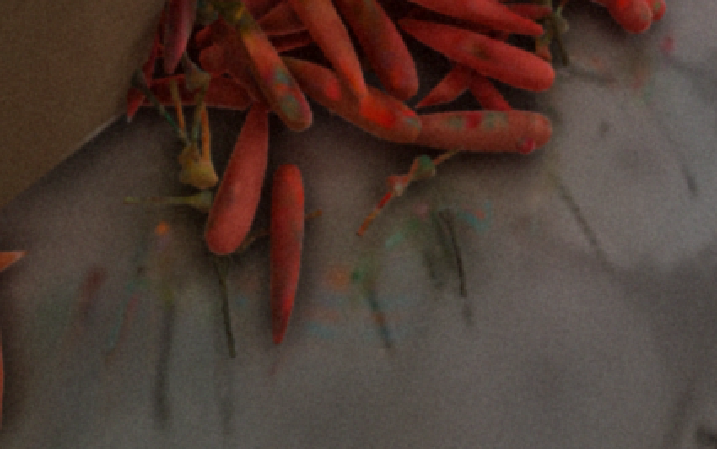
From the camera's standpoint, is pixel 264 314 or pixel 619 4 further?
pixel 619 4

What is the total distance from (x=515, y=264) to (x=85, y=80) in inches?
5.68

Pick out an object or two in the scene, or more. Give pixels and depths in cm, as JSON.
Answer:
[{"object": "red chili", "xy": [240, 174], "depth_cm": 34.2}, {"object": "blotchy chili", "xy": [478, 135], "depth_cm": 35.8}]

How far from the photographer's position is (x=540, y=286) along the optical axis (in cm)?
35.3

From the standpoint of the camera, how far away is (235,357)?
0.33 meters

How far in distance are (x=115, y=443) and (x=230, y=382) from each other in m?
0.04

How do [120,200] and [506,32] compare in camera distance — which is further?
[506,32]

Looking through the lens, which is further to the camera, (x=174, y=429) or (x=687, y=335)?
(x=687, y=335)

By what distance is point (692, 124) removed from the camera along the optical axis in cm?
38.2

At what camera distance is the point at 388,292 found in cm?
34.6

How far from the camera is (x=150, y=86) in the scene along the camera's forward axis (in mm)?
354

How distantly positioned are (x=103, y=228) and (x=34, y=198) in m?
0.02

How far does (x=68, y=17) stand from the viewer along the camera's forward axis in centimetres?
27.7

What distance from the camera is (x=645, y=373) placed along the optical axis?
0.35m

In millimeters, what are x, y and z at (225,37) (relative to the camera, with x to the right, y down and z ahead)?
(-43, -60, 357)

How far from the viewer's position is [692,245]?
0.36 meters

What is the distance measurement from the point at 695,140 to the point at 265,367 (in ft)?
0.55

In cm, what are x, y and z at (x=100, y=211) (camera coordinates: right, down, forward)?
(-8.0, -0.4, 34.5)
